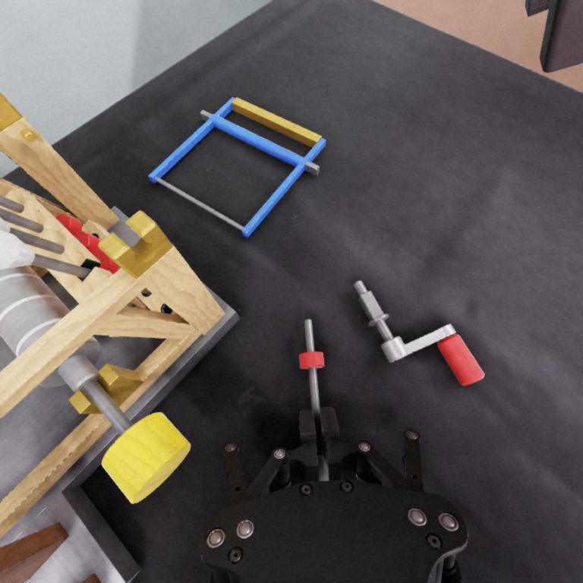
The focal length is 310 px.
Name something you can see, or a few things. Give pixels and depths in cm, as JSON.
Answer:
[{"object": "yellow cylinder", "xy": [136, 449], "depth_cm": 11.8}, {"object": "crank", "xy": [456, 356], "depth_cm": 17.7}]

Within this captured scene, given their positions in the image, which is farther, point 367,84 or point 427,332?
point 367,84

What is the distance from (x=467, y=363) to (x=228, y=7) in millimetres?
788

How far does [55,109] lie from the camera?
50.3cm

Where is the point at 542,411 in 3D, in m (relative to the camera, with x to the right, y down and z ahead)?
(0.144, 0.069, 0.177)

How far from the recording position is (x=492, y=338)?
19.3 centimetres

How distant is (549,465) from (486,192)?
18.3 cm

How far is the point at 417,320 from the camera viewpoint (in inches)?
7.85

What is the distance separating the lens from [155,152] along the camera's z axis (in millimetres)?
262

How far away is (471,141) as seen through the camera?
0.836 ft

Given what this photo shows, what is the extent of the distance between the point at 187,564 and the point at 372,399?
0.13 metres

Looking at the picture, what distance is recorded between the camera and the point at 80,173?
256mm

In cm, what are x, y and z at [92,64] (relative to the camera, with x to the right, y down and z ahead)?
(-32.6, -37.1, 50.5)

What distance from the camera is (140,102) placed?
0.941 ft

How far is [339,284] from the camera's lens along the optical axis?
0.21 m

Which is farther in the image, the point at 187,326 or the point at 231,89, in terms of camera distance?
the point at 231,89

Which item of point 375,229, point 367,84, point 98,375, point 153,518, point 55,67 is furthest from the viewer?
point 55,67

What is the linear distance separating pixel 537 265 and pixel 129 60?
0.68 m
